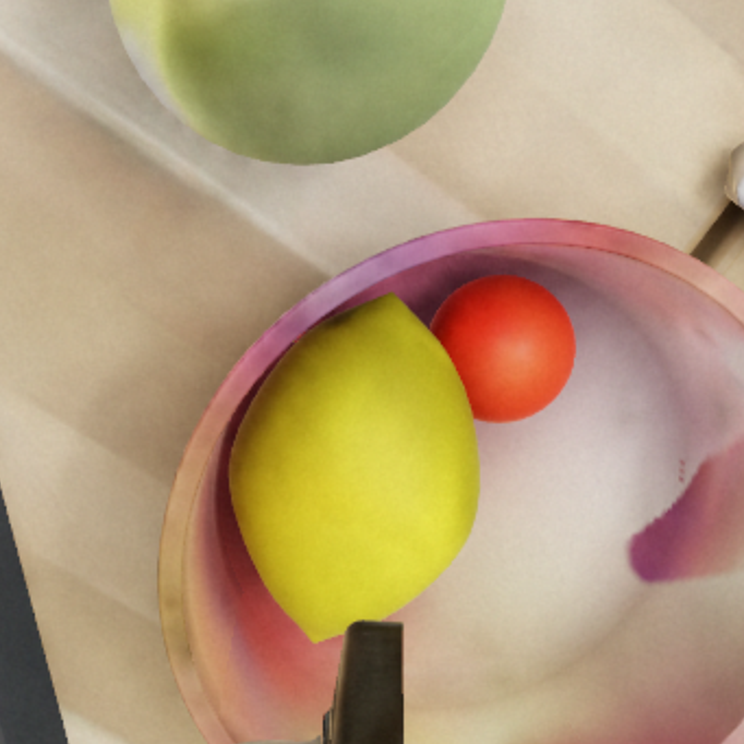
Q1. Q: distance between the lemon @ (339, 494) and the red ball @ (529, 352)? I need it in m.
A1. 0.044 meters

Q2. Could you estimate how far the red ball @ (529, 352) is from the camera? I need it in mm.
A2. 255 millimeters

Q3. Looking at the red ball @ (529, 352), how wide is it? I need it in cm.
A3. 2.3 centimeters

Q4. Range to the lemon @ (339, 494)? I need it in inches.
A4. 9.6 inches

